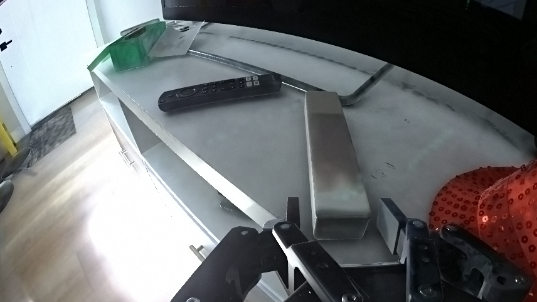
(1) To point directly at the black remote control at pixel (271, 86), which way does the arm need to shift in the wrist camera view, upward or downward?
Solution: Up.
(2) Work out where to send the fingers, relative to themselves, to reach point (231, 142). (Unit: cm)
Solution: 9.0cm left, 3.1cm up and 8.2cm forward.
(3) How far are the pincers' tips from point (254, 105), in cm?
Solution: ~17.6cm.
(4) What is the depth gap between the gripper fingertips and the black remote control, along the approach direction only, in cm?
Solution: ~15.3cm.
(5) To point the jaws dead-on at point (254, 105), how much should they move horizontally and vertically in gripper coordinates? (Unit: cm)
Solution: 7.7cm left and 6.4cm up.
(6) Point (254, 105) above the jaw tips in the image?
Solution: Yes.
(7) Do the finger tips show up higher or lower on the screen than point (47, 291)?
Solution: Higher.
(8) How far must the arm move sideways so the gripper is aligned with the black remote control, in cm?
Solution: 5.8cm left.
